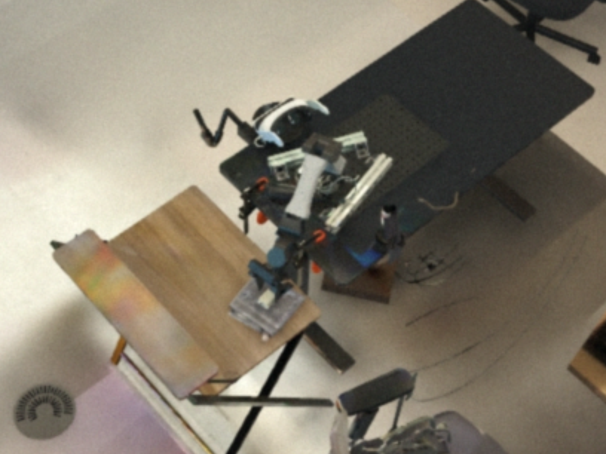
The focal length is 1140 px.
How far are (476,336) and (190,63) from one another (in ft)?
5.70

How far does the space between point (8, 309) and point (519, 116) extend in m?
1.98

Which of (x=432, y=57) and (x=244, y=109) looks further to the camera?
(x=244, y=109)

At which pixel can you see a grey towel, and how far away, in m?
(263,321), 3.423 m

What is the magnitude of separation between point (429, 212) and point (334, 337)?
0.79 meters

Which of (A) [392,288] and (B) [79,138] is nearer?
(A) [392,288]

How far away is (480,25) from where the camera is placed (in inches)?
162.41

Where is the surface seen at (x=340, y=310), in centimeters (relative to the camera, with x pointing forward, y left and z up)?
(429.6, -14.2, -31.5)

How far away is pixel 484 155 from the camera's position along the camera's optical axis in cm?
379.0

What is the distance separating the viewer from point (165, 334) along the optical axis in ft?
10.72

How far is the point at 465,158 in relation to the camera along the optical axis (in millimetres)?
3780

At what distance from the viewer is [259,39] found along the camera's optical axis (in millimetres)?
5048

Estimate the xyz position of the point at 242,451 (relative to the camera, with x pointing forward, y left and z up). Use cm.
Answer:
(396.7, 20.9, -78.1)

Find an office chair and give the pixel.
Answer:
(352, 399)

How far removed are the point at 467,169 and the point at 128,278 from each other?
1.17m

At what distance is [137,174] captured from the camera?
15.132 feet

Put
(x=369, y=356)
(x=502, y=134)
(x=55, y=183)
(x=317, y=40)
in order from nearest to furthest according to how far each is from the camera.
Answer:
(x=502, y=134) < (x=369, y=356) < (x=55, y=183) < (x=317, y=40)

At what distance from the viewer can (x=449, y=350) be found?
4.22 m

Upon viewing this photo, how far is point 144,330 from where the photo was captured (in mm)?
3274
